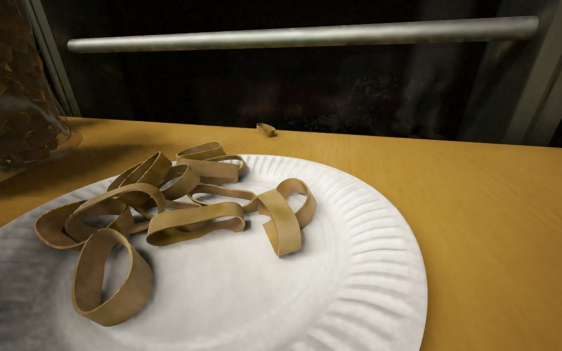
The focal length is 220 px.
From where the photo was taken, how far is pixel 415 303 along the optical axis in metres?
0.08

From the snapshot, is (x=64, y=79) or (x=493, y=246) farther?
(x=64, y=79)

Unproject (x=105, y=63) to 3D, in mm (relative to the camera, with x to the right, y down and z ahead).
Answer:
(-511, -327, 652)

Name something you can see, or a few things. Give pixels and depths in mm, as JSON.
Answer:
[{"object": "tan rubber band", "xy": [285, 190], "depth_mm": 181}]

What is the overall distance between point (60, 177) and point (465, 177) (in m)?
0.41

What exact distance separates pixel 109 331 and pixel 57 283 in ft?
0.15

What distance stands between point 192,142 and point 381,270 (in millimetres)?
314

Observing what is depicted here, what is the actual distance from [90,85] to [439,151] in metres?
0.84

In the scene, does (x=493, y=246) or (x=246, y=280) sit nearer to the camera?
(x=246, y=280)

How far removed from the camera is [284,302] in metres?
0.10

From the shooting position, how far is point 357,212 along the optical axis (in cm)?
14.7

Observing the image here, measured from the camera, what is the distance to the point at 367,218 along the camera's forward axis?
0.14 m

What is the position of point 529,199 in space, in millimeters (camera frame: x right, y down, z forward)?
(206, 20, 186)

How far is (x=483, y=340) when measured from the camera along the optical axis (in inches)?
3.44

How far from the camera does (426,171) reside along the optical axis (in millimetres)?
239

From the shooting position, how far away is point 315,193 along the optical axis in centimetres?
18.3

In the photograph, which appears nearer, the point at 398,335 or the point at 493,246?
the point at 398,335

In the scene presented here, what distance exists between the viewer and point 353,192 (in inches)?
6.45
